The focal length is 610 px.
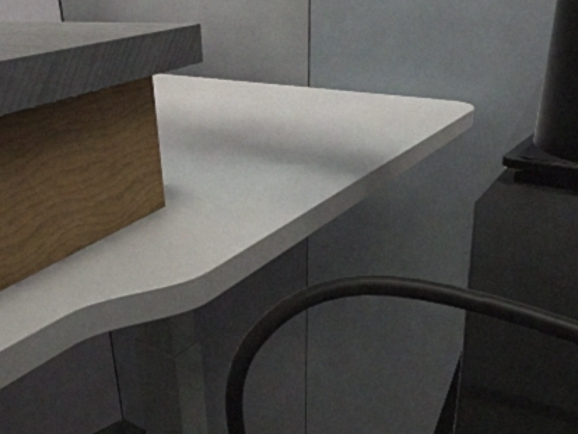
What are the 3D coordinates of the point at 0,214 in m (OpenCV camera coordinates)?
(-0.127, -0.001, 0.255)

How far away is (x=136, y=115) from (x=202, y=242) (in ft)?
0.25

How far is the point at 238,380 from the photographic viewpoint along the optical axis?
14.2 centimetres

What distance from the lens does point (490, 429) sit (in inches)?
5.20

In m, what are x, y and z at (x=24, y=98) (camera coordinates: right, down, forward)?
(-0.105, -0.047, 0.234)

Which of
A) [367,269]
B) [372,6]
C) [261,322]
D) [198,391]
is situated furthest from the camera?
[198,391]

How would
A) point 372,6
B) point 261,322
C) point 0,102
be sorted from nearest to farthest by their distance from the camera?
point 261,322, point 0,102, point 372,6

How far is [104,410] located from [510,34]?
92.9cm

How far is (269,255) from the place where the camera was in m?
0.32

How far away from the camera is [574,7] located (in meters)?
0.25

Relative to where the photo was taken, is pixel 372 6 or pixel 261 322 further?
pixel 372 6

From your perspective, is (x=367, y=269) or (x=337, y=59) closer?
(x=337, y=59)

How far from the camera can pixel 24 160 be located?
0.858 feet

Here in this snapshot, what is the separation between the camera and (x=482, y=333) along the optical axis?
16.5 cm

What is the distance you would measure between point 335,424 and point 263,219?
0.60 metres

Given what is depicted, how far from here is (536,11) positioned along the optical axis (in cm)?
55.9

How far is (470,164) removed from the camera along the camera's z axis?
24.96 inches

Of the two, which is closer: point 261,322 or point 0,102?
point 261,322

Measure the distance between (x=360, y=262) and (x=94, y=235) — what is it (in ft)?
1.56

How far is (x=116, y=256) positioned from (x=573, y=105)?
210 mm

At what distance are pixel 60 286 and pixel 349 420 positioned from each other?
25.70 inches

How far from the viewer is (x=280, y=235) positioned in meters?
0.33

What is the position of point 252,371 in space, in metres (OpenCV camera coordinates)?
(-0.056, 0.234, 0.909)
